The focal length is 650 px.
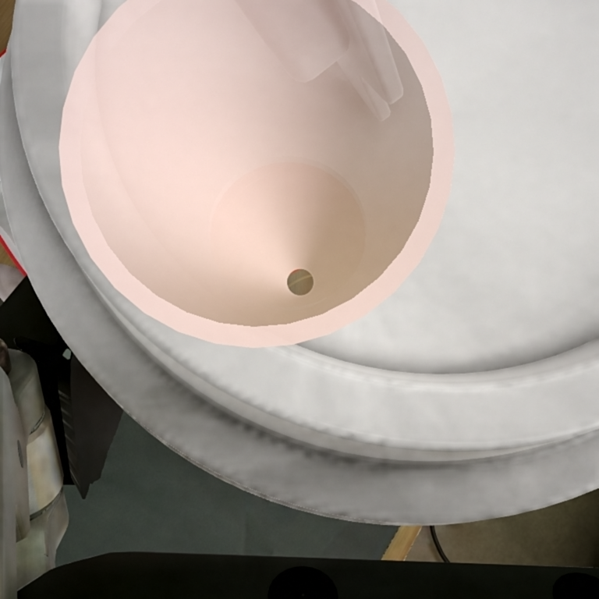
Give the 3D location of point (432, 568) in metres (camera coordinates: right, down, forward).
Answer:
(0.009, 0.019, 0.046)

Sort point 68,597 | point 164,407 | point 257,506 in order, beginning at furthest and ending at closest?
point 257,506 → point 164,407 → point 68,597

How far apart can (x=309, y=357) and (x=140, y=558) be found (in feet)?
0.063

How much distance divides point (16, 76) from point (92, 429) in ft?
0.132

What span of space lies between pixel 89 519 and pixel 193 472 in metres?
0.092

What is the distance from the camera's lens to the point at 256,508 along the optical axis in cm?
53.5

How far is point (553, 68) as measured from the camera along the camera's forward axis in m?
0.063

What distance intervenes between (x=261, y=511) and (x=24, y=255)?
0.499m

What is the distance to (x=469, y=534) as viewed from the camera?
122.5 cm

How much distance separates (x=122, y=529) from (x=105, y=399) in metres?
0.497

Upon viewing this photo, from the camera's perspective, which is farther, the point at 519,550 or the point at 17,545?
the point at 519,550

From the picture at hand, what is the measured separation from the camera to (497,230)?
0.059 m

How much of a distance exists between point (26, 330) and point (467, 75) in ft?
0.183

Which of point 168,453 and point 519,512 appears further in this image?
point 168,453

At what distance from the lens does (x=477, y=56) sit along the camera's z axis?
0.207ft

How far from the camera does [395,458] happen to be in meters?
0.060

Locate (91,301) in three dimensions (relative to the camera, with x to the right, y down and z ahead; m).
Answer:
(-0.021, 0.000, 0.065)

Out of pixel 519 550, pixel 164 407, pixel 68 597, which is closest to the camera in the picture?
pixel 68 597

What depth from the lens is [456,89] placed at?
0.204ft

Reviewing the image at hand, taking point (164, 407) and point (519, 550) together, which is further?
point (519, 550)

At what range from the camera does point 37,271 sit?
0.067 meters

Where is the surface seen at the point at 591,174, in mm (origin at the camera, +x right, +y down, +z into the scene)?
(27, -12, 60)

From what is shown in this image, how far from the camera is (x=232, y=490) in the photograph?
538 mm
